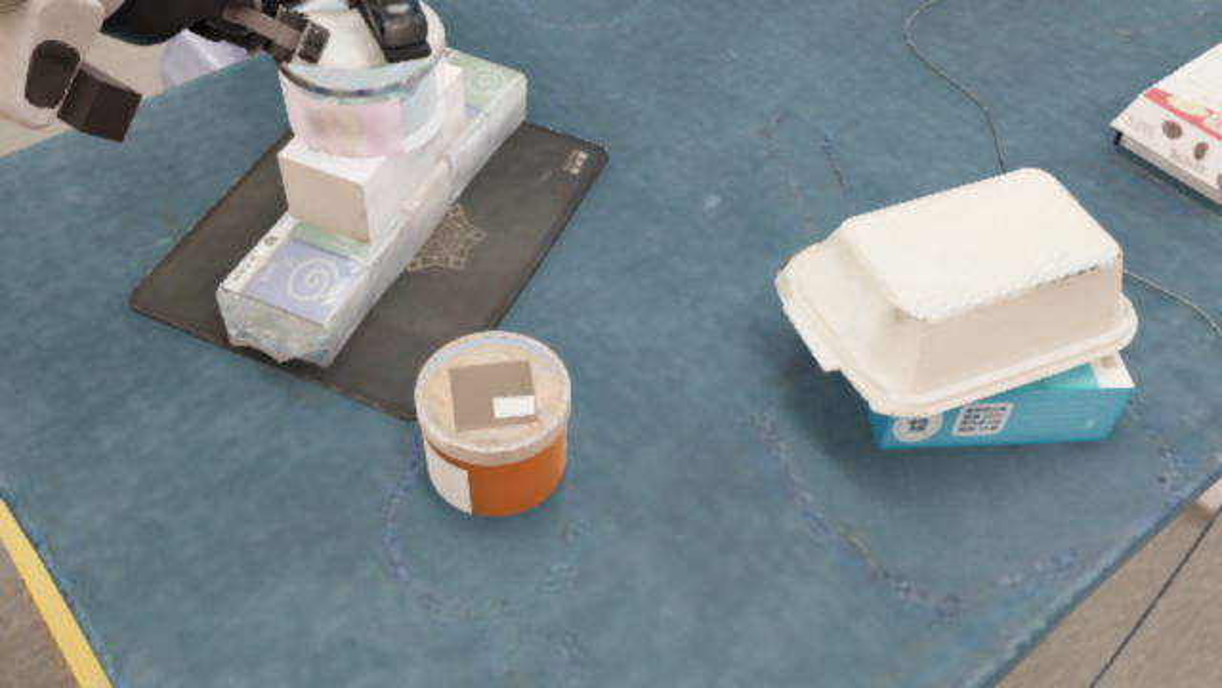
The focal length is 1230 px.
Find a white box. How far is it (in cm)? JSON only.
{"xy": [375, 184], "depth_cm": 75.0}
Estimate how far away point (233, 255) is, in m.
0.822
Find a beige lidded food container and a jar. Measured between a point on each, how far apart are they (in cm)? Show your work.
Beige lidded food container: pixel (930, 327), depth ≈ 64.5 cm
Jar: pixel (512, 488), depth ≈ 67.7 cm
Difference in the image plane ≈ 23.9 cm
Depth difference = 67.7 − 64.5 = 3.2 cm
Total distance = √(difference in the image plane² + depth difference²) = √(23.9² + 3.2²) = 24.1 cm
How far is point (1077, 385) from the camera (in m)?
0.706
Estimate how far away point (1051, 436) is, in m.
0.737
